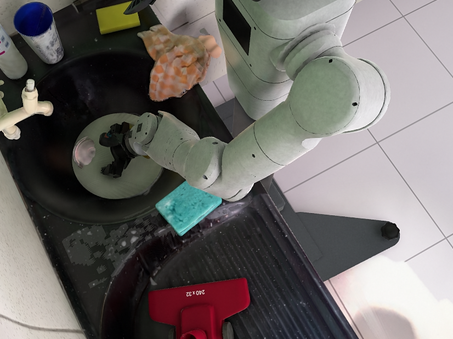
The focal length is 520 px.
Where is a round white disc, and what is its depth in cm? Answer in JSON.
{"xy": [81, 150], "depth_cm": 144.3}
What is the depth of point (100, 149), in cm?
145.2
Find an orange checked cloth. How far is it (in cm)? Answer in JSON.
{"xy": [186, 63], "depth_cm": 131.4}
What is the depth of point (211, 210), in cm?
120.2
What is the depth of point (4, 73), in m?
1.321
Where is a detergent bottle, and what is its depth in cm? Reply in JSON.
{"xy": [7, 59], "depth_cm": 126.7}
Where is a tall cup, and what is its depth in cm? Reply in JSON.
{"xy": [38, 35], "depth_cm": 121.3}
